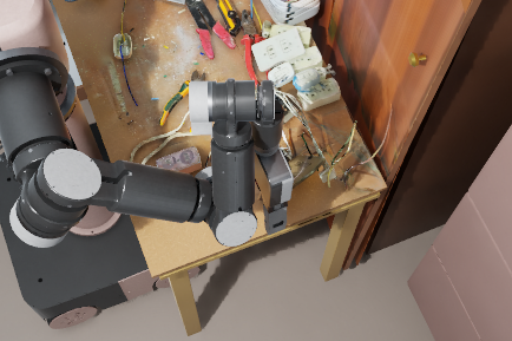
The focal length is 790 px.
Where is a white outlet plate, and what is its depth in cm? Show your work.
Pixel: (293, 46)
Edge pixels: (256, 59), (301, 40)
Size in the image = √((301 − 256)² + (59 − 40)²) = 49 px
Real size ≈ 11.3 cm
Distance from the camera = focal length × real size / size in the image = 790 × 11.3 / 49 = 182.2 cm
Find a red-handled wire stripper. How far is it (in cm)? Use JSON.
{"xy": [194, 0], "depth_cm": 189.0}
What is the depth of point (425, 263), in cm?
218.4
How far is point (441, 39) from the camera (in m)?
1.30
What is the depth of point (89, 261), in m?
2.15
